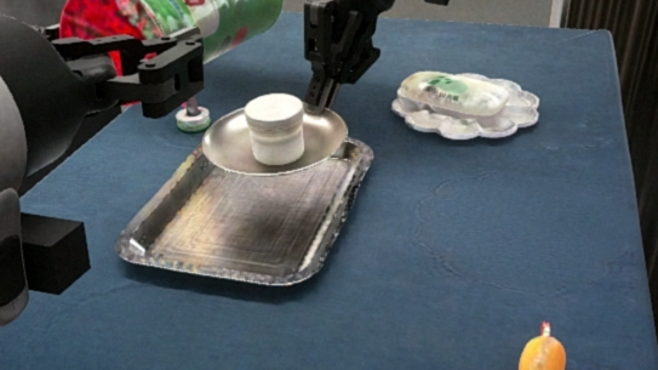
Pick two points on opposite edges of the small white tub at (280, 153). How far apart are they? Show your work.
Physical size ≈ 4.7 cm
Edges: (252, 145), (302, 140)
Size in the image = sqrt((302 - 252)^2 + (145 - 140)^2) = 50 px
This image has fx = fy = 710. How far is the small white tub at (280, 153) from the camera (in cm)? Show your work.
Distance = focal length * physical size / size in the image = 710 * 4.7 / 50 = 66.7 cm
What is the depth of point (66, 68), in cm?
32.2
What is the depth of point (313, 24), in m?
0.685
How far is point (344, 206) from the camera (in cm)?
65.6
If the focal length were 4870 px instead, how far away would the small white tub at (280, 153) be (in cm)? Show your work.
Distance = focal length * physical size / size in the image = 4870 * 4.7 / 50 = 457.8 cm
